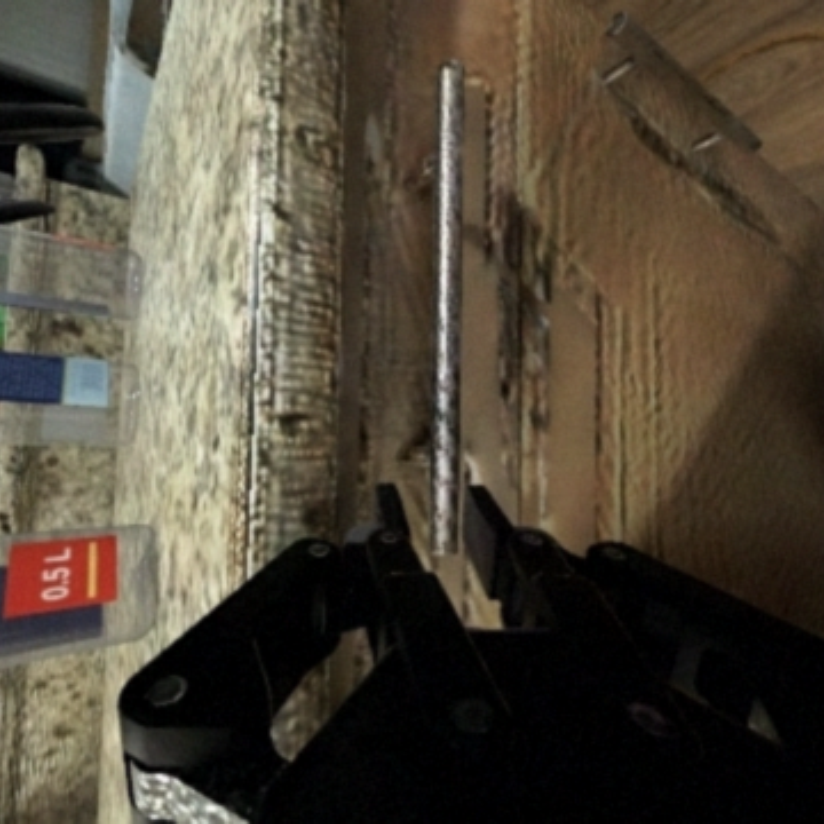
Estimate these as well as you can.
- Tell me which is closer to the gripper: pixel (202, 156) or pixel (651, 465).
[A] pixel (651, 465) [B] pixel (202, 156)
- B
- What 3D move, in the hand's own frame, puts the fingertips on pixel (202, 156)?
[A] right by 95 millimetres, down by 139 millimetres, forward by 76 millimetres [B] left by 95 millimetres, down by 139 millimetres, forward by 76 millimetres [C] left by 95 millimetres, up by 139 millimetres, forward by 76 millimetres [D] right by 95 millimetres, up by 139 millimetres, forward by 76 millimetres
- C
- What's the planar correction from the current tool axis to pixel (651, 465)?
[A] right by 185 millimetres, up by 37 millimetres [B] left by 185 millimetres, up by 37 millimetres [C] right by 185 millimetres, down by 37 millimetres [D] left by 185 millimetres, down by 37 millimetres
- C
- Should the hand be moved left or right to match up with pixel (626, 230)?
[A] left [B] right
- B
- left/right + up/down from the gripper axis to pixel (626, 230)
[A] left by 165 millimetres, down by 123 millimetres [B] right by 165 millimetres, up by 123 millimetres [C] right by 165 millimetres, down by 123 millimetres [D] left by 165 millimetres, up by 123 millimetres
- B
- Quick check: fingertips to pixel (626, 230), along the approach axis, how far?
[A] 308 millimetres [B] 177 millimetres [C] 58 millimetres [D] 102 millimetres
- B
